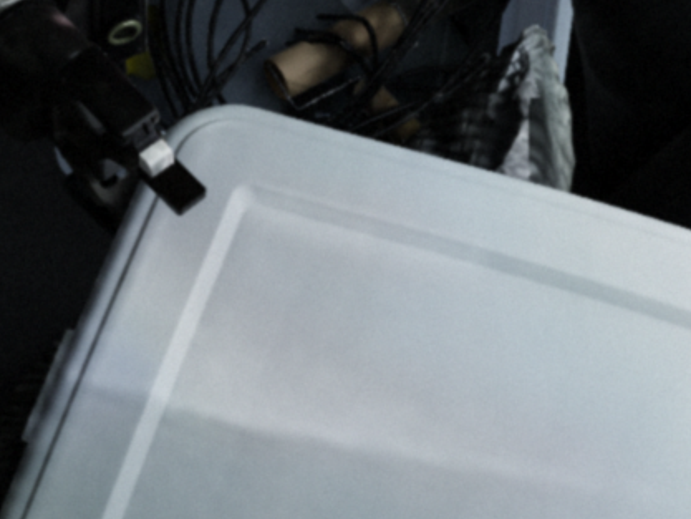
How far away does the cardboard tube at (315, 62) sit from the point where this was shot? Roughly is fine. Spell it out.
one hundred sixty-seven centimetres
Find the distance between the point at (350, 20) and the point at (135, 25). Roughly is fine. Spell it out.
forty-two centimetres
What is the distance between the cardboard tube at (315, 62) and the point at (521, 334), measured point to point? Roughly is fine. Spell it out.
fifty-two centimetres
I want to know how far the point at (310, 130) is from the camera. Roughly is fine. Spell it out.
one hundred twenty-five centimetres
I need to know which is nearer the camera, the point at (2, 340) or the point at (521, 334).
the point at (521, 334)
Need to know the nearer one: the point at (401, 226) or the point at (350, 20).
the point at (401, 226)
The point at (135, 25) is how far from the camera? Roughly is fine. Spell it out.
one hundred thirty centimetres
